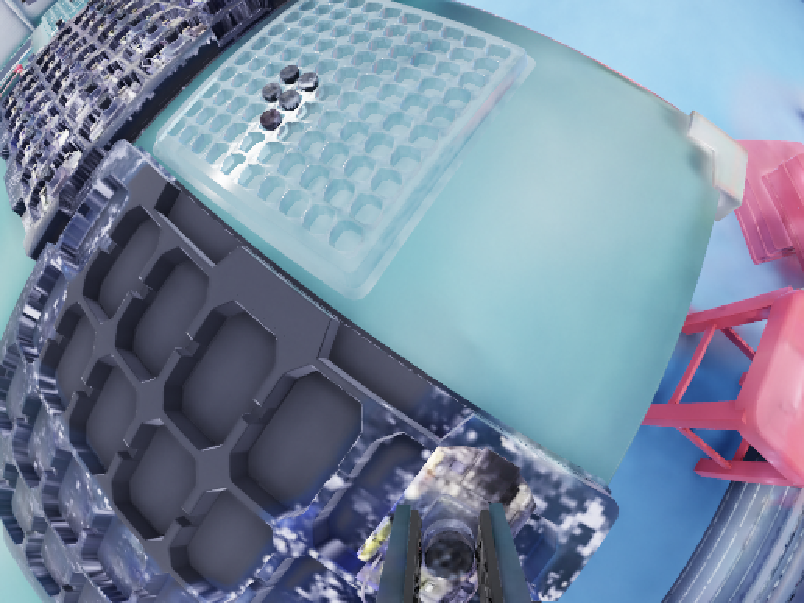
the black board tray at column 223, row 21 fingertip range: 0.385m
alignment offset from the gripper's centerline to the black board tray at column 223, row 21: left 0.191m; up 0.271m
